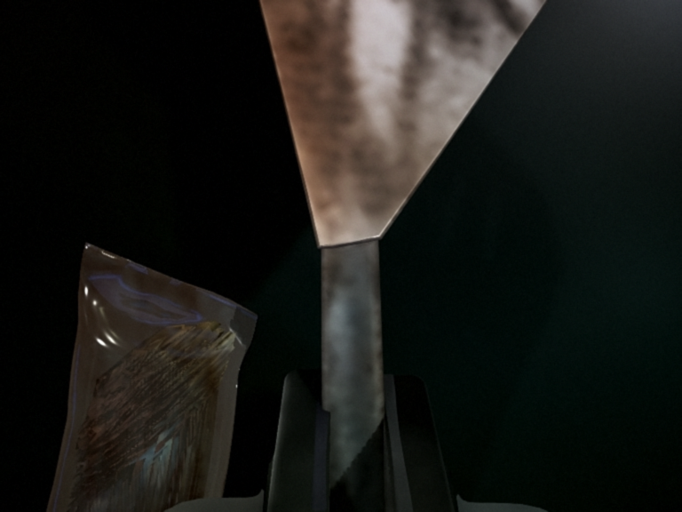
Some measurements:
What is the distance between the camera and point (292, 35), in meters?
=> 0.101 metres
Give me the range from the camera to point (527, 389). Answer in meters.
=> 0.186 metres
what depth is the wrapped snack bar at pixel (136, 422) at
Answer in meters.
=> 0.173 metres
